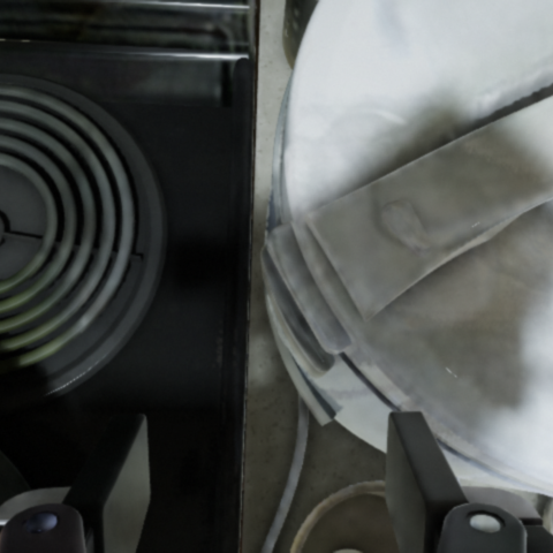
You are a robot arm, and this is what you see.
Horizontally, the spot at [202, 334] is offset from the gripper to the left.
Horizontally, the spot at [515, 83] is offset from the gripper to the right.
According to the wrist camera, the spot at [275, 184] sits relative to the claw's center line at 4.7 cm up.
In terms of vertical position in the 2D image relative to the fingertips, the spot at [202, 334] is further up.
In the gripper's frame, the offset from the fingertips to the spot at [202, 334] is 4.6 cm left, 6.0 cm down and 26.8 cm forward.
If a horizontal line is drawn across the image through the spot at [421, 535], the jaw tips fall above it.
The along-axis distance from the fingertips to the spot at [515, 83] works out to 12.8 cm.
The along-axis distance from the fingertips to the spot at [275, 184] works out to 13.9 cm.
